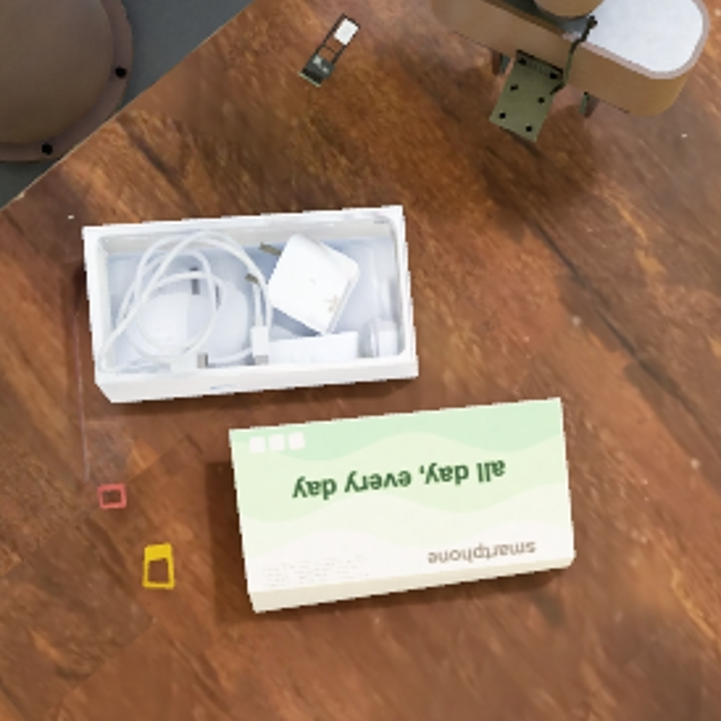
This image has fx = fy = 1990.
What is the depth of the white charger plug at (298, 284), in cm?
114.8
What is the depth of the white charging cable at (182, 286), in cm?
110.4
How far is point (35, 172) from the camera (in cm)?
186.9
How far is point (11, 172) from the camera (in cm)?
186.9
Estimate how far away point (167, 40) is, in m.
1.872
